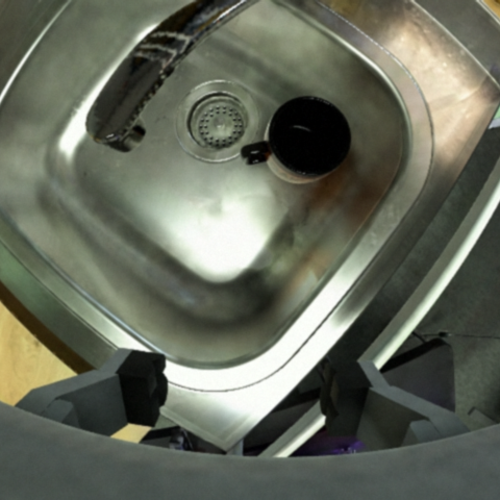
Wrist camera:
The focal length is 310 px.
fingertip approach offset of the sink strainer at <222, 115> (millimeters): 358
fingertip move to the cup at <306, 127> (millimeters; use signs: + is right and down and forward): (+70, -154, +325)
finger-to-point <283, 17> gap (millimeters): 317
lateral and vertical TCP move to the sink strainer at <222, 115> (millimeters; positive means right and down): (-48, -180)
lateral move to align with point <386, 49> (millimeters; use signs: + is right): +130
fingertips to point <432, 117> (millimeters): 290
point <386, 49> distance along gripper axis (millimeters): 181
